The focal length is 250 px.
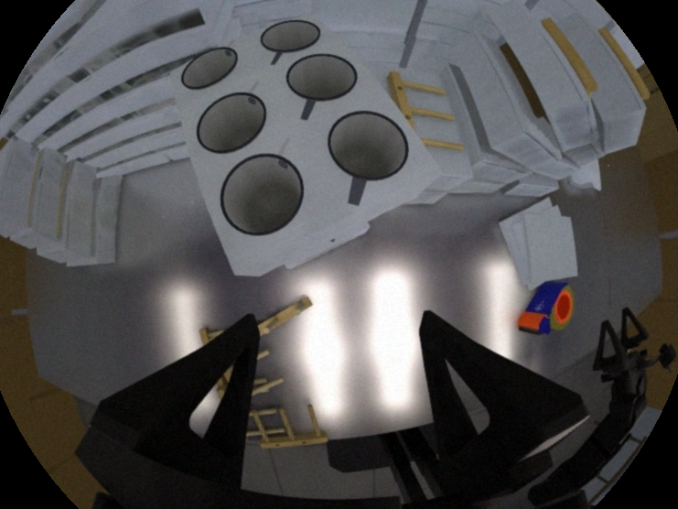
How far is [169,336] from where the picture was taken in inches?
16.06

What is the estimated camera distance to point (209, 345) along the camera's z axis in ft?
0.236

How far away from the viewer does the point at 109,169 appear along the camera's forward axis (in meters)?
0.392

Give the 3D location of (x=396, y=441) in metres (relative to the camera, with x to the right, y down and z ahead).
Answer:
(0.215, 0.691, 0.728)

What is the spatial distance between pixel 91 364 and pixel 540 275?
3.666ft

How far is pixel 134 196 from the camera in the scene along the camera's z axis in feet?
1.400

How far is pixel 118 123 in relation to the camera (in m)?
0.266

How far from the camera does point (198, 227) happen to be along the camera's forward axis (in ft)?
1.415

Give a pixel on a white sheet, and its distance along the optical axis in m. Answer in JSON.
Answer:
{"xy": [555, 233], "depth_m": 0.435}

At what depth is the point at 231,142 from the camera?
188mm

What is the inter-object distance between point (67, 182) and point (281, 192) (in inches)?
19.12

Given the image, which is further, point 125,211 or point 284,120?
point 125,211

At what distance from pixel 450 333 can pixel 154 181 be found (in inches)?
23.69

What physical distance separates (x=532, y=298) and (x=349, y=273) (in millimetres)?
442

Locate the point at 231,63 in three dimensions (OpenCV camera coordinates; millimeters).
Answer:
(-98, -175, 167)

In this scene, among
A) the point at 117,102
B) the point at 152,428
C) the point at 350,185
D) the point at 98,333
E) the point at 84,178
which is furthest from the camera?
the point at 98,333

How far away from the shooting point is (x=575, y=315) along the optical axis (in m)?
0.468

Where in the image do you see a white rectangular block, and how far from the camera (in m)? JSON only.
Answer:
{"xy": [544, 64], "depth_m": 0.163}

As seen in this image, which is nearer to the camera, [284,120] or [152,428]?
[152,428]
